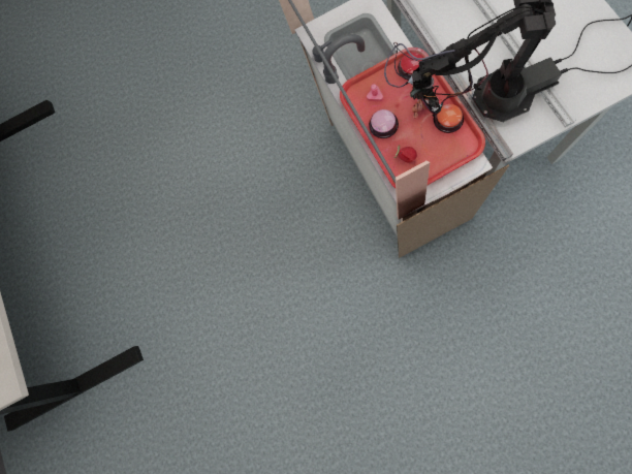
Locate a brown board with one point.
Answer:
[409, 229]

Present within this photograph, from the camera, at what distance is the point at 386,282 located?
195.5cm

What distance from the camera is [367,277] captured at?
6.481ft

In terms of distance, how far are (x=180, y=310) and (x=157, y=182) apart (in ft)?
2.106

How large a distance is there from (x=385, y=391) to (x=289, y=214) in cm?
88.1

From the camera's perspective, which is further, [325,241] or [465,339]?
[325,241]

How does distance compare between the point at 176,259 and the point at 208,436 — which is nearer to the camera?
the point at 208,436

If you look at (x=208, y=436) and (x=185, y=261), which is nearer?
(x=208, y=436)

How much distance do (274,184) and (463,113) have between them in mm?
1089

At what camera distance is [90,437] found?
2086 millimetres

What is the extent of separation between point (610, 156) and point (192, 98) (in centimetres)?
202.3

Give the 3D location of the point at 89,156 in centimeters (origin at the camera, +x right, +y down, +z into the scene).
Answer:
(-115.4, -41.7, 235.2)

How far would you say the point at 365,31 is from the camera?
4.705 ft

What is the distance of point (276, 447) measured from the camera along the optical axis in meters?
1.927

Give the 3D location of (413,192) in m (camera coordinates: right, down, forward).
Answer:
(0.237, -0.108, 1.056)

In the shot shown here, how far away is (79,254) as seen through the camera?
2.260 metres

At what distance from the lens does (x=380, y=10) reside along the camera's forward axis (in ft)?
4.519

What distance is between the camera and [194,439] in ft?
6.552
